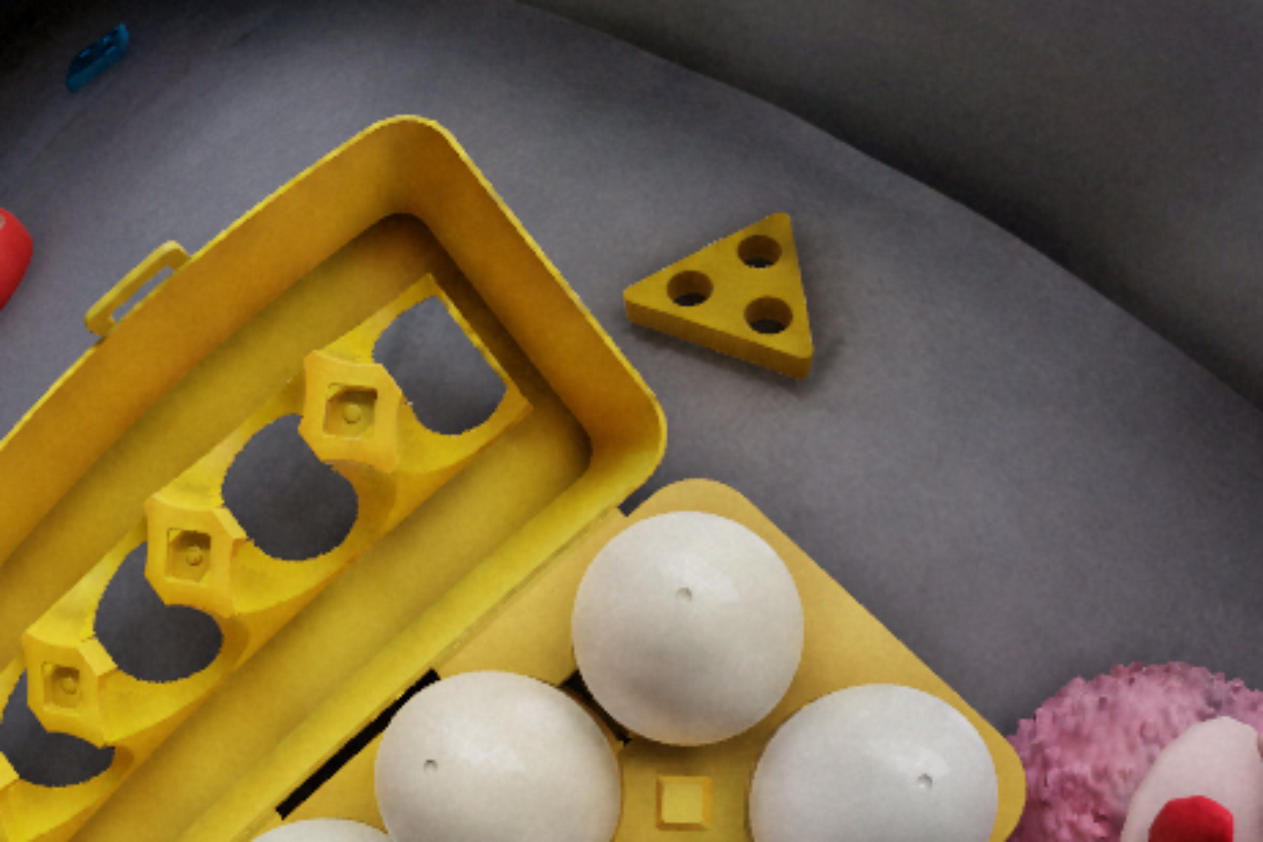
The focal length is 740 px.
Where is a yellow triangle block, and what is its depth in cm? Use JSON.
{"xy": [714, 266], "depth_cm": 18.9}
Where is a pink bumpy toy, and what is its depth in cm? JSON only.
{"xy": [1130, 829], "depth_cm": 9.7}
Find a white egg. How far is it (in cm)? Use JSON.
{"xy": [911, 783], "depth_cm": 9.1}
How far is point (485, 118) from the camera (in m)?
0.236
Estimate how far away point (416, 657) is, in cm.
13.4
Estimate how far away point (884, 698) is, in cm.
10.6
